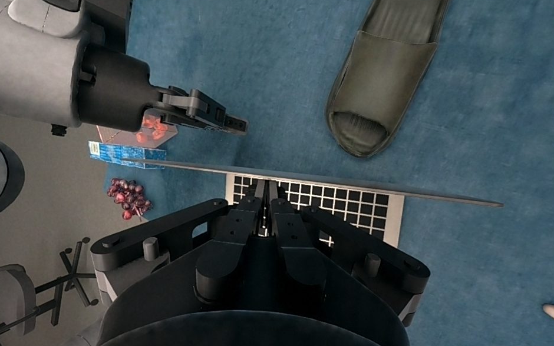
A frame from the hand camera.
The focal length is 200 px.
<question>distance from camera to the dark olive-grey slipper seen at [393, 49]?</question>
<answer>23 centimeters.</answer>
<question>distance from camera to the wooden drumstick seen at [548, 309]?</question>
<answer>25 centimeters.</answer>
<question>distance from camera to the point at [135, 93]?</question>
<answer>18 centimeters.</answer>
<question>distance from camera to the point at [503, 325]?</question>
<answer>27 centimeters.</answer>
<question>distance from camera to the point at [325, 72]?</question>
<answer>33 centimeters.</answer>
